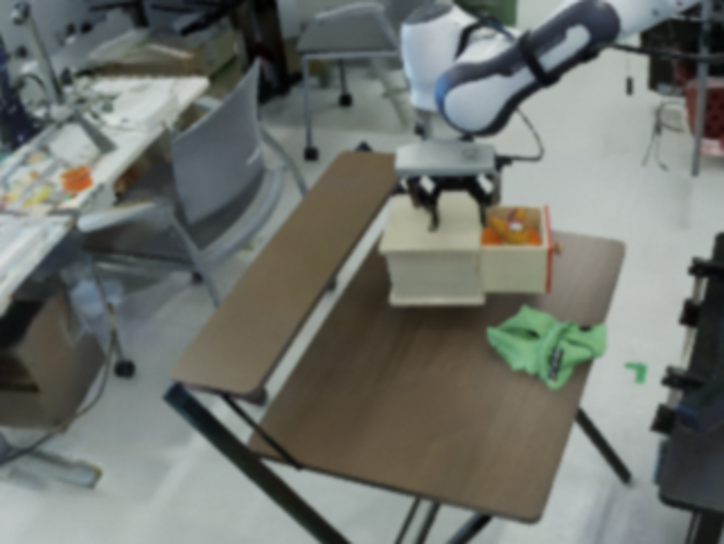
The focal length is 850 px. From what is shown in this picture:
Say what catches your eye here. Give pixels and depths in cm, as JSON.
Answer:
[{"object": "green cloth", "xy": [531, 346], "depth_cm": 128.1}]

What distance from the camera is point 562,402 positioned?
121.1 cm

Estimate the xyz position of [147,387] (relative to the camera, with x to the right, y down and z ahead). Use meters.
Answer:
(-0.626, 0.327, 2.419)

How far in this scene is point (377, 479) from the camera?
1149 mm

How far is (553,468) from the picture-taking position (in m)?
1.119

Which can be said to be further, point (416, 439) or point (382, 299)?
point (382, 299)

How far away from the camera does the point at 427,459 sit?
3.821 ft

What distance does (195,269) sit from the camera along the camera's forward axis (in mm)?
2073

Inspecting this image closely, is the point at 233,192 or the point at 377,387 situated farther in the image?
the point at 233,192

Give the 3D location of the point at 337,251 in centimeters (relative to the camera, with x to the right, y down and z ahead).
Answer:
(-3.9, -3.2, 136.2)

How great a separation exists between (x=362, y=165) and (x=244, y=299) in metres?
0.396

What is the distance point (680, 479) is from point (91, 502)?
1.589 meters

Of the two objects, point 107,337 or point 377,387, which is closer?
point 377,387

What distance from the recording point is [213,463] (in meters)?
2.143

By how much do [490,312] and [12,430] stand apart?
64.36 inches

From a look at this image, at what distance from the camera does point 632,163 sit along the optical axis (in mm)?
3009

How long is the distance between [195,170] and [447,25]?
1.029 metres

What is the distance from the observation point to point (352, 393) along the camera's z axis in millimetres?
1287
